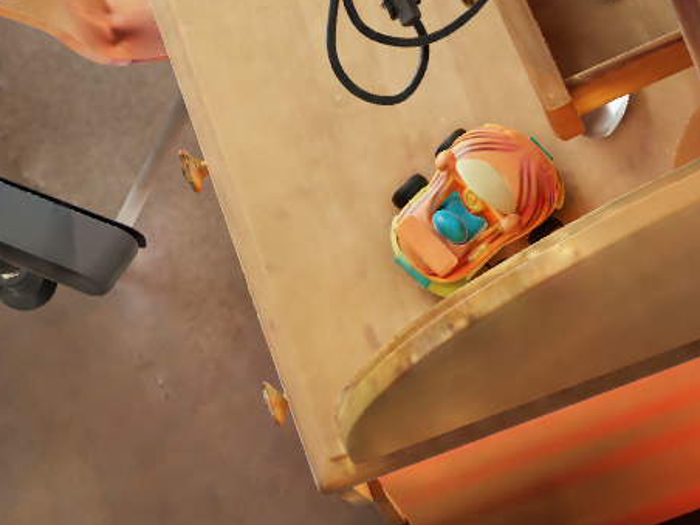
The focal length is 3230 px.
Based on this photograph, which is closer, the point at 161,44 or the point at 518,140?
the point at 518,140

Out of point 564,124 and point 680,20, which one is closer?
point 680,20

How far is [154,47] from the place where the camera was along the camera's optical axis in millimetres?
2600

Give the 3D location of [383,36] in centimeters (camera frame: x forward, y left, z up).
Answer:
(177.2, -1.8, 12.4)

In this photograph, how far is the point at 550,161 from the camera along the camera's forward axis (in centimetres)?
216.7

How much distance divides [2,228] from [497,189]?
1.705 ft

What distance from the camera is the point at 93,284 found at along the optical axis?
1.70 metres

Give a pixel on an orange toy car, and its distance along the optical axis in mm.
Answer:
(470, 199), 2155 mm

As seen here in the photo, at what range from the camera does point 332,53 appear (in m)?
1.77

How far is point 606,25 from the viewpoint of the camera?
2050mm

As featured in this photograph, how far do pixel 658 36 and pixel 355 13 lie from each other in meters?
0.34

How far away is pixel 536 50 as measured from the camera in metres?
1.99

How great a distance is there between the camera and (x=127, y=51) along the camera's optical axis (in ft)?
8.49

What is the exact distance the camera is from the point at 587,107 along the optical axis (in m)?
2.04

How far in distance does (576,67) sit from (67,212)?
46.2 centimetres

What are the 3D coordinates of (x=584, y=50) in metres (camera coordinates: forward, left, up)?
(2.049, -0.149, 0.134)

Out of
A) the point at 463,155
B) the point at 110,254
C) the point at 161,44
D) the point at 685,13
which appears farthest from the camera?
the point at 161,44

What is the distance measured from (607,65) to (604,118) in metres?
0.21
